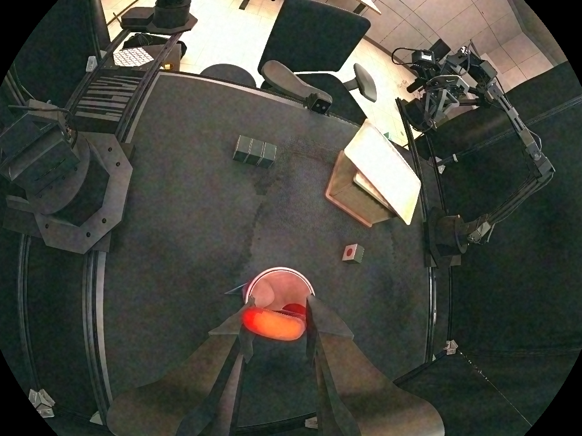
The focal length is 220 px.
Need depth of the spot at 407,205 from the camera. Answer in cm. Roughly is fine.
about 43 centimeters
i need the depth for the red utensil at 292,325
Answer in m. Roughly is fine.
about 0.06 meters
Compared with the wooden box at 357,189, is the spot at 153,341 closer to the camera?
yep
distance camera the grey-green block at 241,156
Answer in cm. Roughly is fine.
about 39 centimeters
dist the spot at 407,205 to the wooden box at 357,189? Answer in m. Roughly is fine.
about 0.13 meters
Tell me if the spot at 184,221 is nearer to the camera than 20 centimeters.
nope
